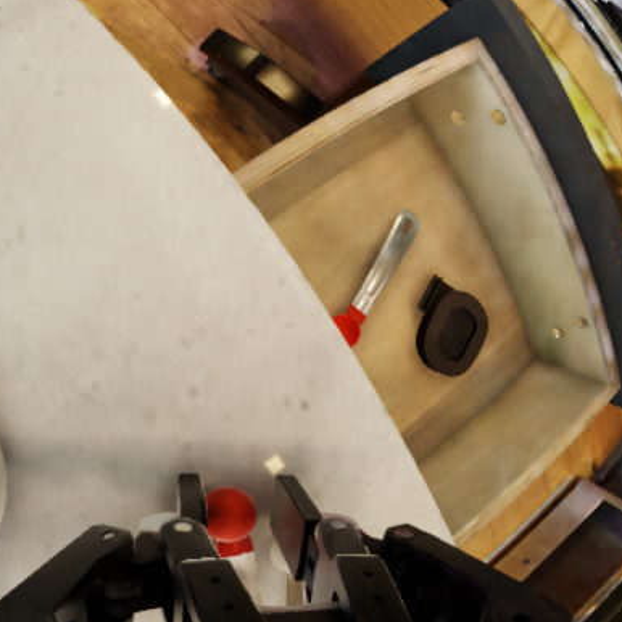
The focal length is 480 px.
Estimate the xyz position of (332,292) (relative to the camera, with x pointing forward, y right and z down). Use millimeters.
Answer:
(333, 15, -13)

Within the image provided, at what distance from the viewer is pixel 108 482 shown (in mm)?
143

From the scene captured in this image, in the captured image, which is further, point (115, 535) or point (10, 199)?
point (10, 199)

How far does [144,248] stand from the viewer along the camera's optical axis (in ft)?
0.47

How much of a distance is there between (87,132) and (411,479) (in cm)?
17.3

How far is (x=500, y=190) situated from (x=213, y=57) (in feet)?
2.52

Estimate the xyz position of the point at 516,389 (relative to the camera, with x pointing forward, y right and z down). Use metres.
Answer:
(0.389, 0.179, 0.057)

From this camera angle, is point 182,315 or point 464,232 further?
point 464,232

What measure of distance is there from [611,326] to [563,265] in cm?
5.8

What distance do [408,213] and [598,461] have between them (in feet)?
5.83

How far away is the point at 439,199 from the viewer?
35.8 cm

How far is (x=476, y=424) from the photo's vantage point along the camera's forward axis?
14.90 inches

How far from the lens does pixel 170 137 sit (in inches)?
5.66

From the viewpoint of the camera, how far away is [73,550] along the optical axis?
0.09m

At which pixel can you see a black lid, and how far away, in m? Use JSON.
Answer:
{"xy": [445, 310], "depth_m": 0.348}

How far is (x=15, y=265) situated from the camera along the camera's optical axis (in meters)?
0.13

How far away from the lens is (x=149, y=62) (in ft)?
3.20

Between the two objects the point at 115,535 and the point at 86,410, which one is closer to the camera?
the point at 115,535
